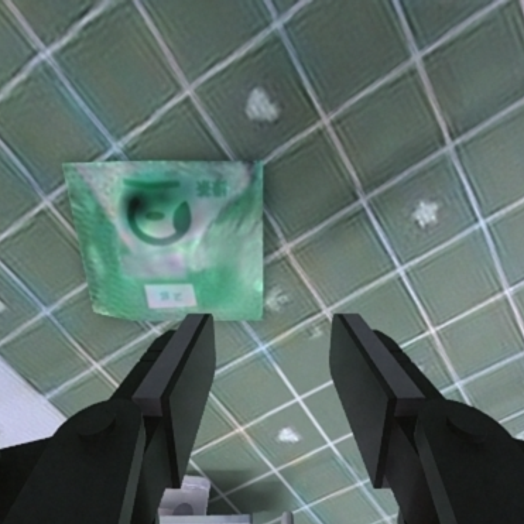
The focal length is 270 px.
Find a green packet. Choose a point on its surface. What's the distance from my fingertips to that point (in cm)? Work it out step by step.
Where the fingertips would meet: pixel (273, 351), depth: about 8.1 cm
Green packet: pixel (173, 228), depth: about 14.4 cm
Forward = object depth - fingertip depth = 14.4 - 8.1 = 6.3 cm
Right of the fingertips: about -5.2 cm
Down from the fingertips: about -4.7 cm
Total distance = sqrt(forward^2 + right^2 + down^2) = sqrt(6.3^2 + (-5.2)^2 + (-4.7)^2) = 9.4 cm
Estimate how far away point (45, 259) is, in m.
0.155
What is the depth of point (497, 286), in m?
0.162
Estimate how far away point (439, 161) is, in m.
0.141
